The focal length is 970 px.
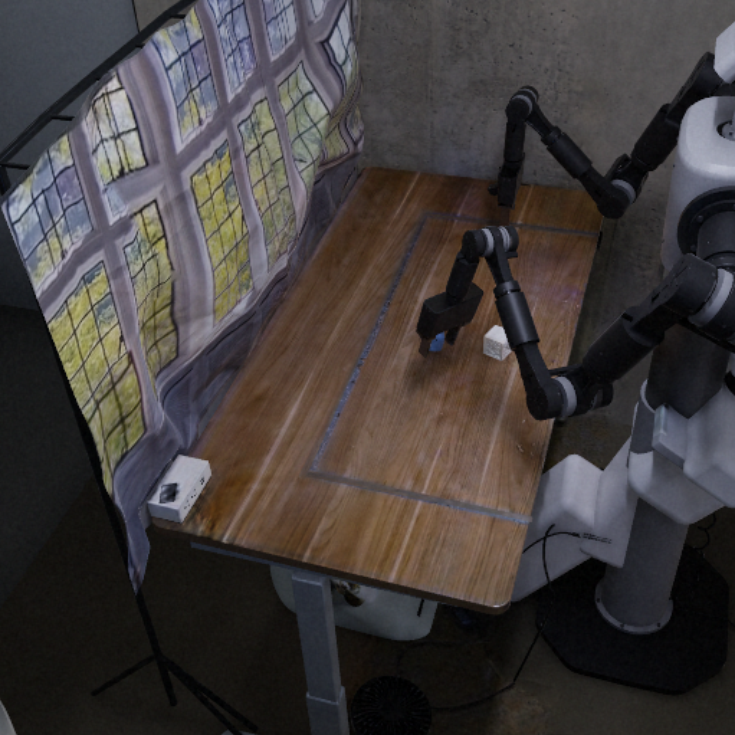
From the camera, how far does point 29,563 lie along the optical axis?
117.45 inches

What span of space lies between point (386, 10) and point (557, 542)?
1.519 meters

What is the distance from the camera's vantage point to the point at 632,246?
2.902m

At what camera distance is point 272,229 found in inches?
86.19

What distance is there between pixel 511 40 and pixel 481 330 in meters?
0.834

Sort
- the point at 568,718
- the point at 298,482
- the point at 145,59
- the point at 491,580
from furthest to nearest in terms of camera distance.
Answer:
the point at 568,718
the point at 298,482
the point at 491,580
the point at 145,59

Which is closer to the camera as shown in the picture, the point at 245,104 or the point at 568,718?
the point at 245,104

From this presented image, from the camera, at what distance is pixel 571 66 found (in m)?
2.621

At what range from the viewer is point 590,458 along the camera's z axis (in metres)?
3.225

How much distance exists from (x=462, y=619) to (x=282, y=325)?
40.02 inches

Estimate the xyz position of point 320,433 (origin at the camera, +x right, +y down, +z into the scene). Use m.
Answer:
(-0.104, 0.145, 2.123)

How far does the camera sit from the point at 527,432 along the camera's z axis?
210.2 centimetres

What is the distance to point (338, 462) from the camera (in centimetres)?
205.6

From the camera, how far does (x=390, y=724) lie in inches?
95.93

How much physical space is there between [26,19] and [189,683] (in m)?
2.123

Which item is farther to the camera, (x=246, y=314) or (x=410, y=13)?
(x=410, y=13)

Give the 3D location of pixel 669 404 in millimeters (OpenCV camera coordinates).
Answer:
(669, 83, 2168)
